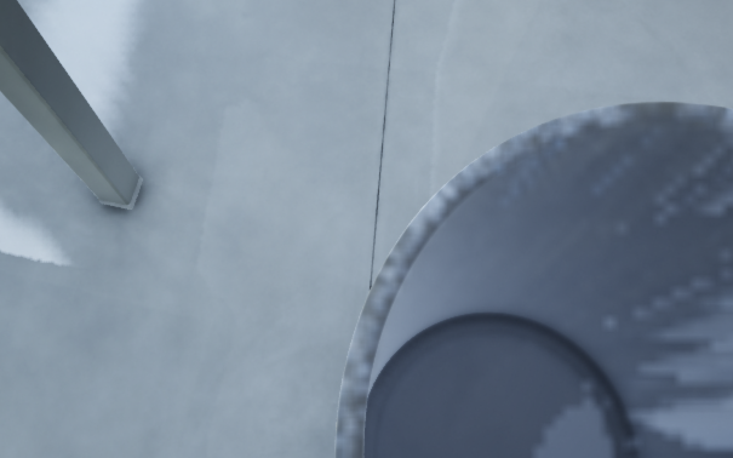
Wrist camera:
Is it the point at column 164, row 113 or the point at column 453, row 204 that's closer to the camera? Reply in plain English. The point at column 164, row 113 and the point at column 453, row 204 differ in depth, and the closer of them is the point at column 453, row 204.
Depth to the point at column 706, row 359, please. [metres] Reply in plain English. Relative to the camera, the point at column 706, row 359 sits at a depth of 0.313 m.
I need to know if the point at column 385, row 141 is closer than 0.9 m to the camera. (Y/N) Y.
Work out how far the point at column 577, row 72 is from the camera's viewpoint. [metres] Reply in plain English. Looking through the camera, the point at column 577, row 72 is about 0.506 m away.
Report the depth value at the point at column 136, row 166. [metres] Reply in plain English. In this image, the depth of the point at column 136, row 166 is roughly 0.447 m.
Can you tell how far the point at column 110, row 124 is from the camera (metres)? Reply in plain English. The image puts the point at column 110, row 124 at a depth of 0.458 m.
